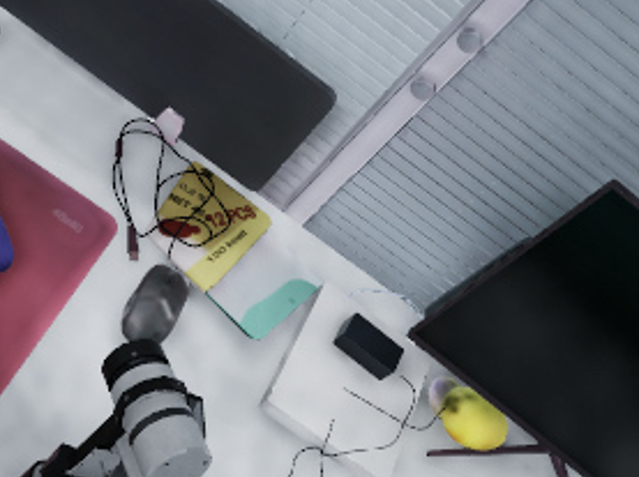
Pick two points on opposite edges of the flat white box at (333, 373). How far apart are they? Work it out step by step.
Physical size: about 19.7 cm
Endpoints: (290, 343), (406, 423)
Size in the image = sqrt((406 - 290)^2 + (423 - 343)^2) = 141 px
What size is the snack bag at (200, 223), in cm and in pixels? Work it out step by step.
Physical size: about 13.9 cm
Endpoints: (168, 193), (239, 259)
Size in the image = sqrt((239 - 168)^2 + (259 - 193)^2) = 97 px
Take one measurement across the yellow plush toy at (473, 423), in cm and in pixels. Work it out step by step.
Physical size: about 12.4 cm
Endpoints: (429, 387), (500, 444)
Size in the image = sqrt((500 - 429)^2 + (444 - 387)^2) = 91 px
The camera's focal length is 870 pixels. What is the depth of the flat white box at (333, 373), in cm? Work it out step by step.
Distance = focal length * physical size / size in the image = 870 * 19.7 / 141 = 121.6 cm
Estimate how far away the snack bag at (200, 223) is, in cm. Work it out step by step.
Distance = focal length * physical size / size in the image = 870 * 13.9 / 97 = 124.7 cm
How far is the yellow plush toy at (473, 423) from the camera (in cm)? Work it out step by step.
Distance = focal length * physical size / size in the image = 870 * 12.4 / 91 = 118.5 cm
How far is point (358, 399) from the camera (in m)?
1.177
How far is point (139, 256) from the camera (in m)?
1.164
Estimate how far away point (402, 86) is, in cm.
109.3
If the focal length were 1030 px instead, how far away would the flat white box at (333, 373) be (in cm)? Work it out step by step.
Distance = focal length * physical size / size in the image = 1030 * 19.7 / 141 = 143.9 cm
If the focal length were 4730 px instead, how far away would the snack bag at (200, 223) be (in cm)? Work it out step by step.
Distance = focal length * physical size / size in the image = 4730 * 13.9 / 97 = 677.8 cm
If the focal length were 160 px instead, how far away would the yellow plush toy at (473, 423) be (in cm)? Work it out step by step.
Distance = focal length * physical size / size in the image = 160 * 12.4 / 91 = 21.8 cm
